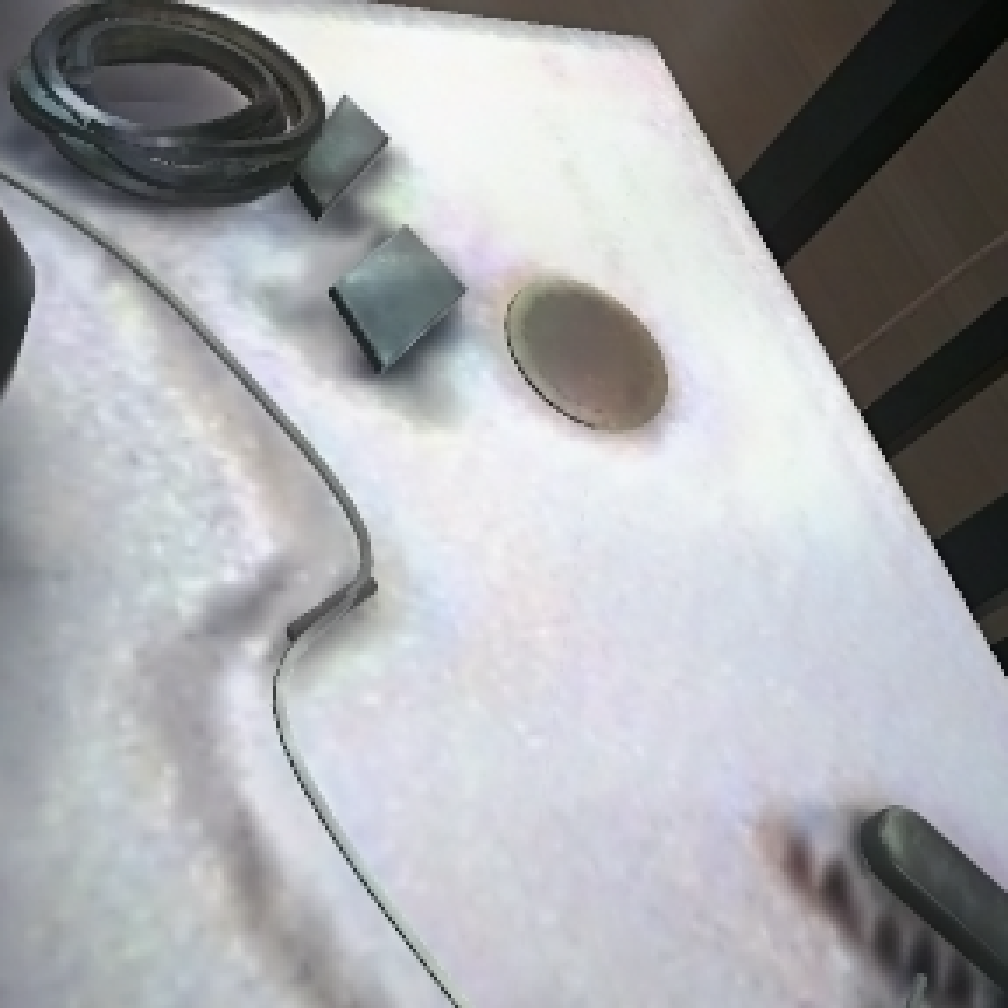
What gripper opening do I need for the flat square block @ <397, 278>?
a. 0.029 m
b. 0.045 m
a. 0.029 m
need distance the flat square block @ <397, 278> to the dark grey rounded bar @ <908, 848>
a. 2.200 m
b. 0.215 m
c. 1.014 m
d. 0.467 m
b. 0.215 m
